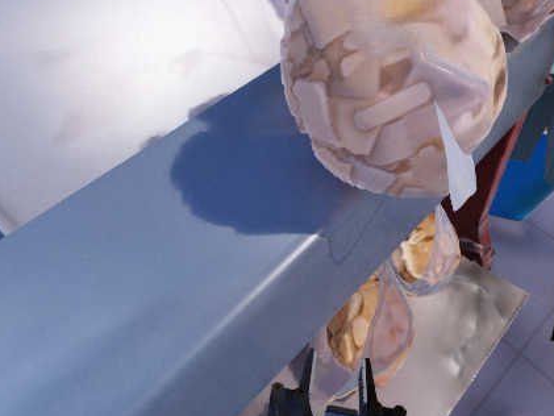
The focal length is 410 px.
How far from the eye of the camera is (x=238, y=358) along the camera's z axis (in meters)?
0.233

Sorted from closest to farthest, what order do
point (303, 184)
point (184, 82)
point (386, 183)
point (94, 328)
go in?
1. point (386, 183)
2. point (94, 328)
3. point (303, 184)
4. point (184, 82)

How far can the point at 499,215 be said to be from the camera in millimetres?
1310

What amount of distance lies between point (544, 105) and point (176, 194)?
630 mm

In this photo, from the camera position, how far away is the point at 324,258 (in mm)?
240

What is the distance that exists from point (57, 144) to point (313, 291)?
0.386m

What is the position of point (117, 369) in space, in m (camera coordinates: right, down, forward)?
(-0.072, 0.073, 0.204)

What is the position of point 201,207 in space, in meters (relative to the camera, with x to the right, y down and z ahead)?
(-0.044, -0.002, 0.253)

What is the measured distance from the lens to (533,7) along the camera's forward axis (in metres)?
0.252

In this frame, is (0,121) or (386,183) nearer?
(386,183)

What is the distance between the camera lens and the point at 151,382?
0.197 meters

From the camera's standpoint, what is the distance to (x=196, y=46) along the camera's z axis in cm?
55.4

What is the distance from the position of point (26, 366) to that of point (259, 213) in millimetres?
133

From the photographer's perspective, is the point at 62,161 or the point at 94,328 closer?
the point at 94,328

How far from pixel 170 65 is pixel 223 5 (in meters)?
0.121

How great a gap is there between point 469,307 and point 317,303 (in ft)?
1.420

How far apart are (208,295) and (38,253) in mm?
114

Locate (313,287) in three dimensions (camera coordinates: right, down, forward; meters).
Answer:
(0.024, 0.047, 0.254)

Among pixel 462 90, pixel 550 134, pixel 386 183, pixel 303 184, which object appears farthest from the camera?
pixel 550 134

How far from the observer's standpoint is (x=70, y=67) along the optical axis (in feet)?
1.623

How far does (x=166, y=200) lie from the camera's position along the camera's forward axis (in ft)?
0.859

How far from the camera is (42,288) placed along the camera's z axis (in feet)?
0.788

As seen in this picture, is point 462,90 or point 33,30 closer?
point 462,90
